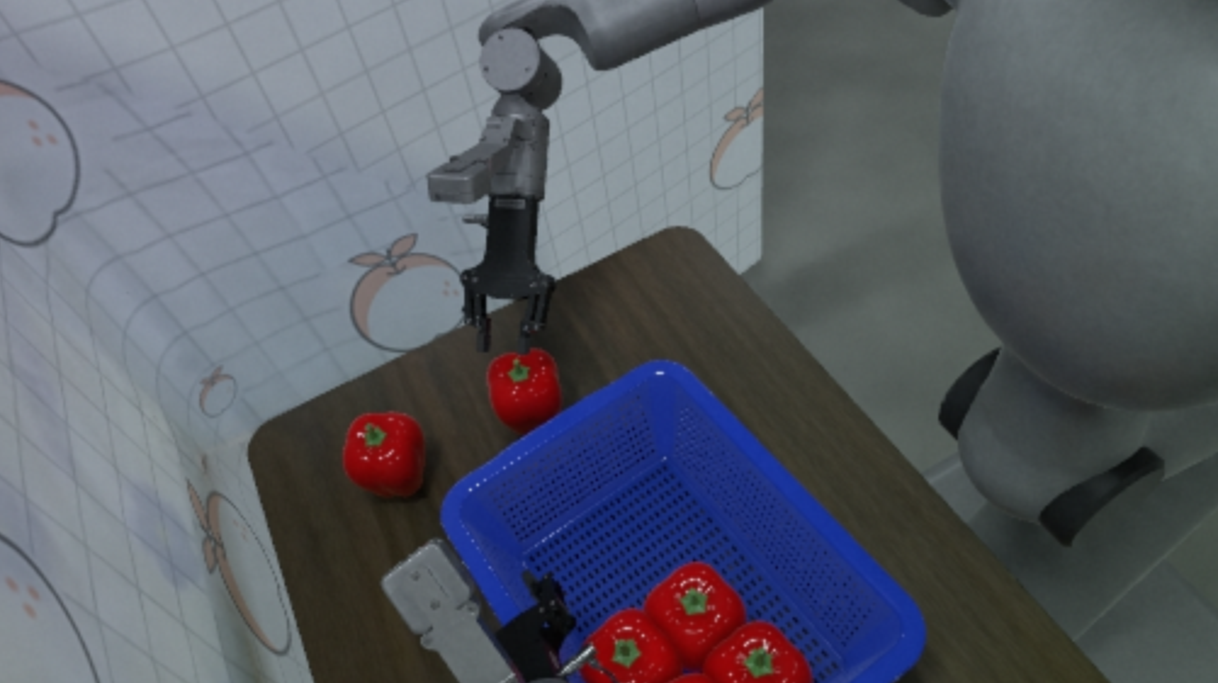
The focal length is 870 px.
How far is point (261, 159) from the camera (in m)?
1.030
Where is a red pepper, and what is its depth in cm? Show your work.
Pixel: (387, 438)
Edges: (343, 455), (425, 455)
Size in the image = 425 - 343 = 82 px
Real size ≈ 8.1 cm
Distance = focal length · real size / size in the image = 870 · 8.1 / 82 = 85.9 cm
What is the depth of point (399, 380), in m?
1.013
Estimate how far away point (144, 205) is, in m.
0.997
